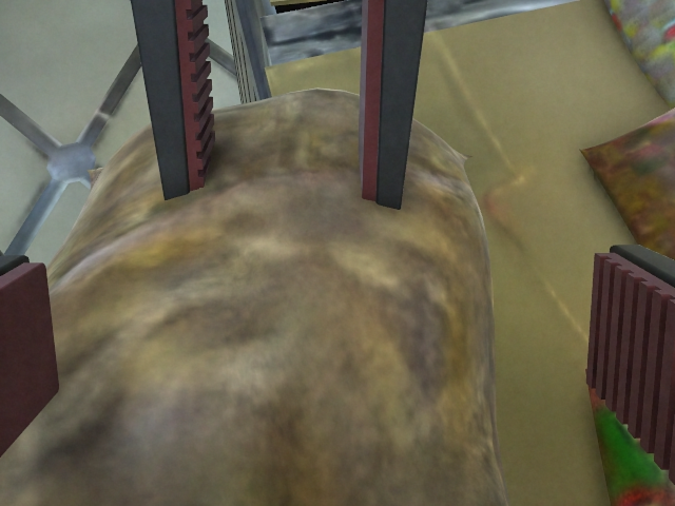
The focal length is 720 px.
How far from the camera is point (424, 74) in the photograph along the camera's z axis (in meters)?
0.484

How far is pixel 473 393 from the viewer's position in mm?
157

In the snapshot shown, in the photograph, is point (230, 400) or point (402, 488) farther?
point (402, 488)

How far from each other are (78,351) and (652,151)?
37.5 cm

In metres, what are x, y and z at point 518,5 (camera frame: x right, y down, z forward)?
(0.129, -0.176, 0.515)

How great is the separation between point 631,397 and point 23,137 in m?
1.545

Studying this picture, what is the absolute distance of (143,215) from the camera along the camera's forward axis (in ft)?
0.507

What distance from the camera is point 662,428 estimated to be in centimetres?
8.9

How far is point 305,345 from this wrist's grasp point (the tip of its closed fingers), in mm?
10

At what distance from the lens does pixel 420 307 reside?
0.480 feet

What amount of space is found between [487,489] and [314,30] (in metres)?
0.417

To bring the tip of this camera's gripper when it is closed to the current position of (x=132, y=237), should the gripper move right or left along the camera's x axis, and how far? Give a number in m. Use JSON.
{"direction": "left", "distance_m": 0.039}

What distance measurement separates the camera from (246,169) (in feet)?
0.526

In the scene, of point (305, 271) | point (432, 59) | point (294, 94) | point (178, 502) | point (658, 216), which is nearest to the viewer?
point (178, 502)

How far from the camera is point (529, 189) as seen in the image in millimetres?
446

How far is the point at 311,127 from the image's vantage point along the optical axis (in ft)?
0.592

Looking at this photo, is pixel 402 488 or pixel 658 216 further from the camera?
pixel 658 216

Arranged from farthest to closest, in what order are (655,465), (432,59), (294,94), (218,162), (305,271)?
(432,59) → (655,465) → (294,94) → (218,162) → (305,271)

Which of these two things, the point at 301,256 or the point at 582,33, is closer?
the point at 301,256

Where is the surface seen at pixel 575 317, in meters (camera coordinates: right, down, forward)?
(0.135, 0.037, 0.410)

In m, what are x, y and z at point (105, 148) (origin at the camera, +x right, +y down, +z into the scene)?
(-0.466, -0.211, 1.458)

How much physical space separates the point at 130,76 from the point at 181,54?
4.885ft

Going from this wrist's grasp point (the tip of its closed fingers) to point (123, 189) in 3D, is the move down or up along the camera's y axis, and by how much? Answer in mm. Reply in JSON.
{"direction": "up", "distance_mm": 23}

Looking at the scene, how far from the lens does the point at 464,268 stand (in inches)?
6.29

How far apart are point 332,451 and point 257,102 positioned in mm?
103

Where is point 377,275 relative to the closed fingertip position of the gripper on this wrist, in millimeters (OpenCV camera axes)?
(10, -4, 18)
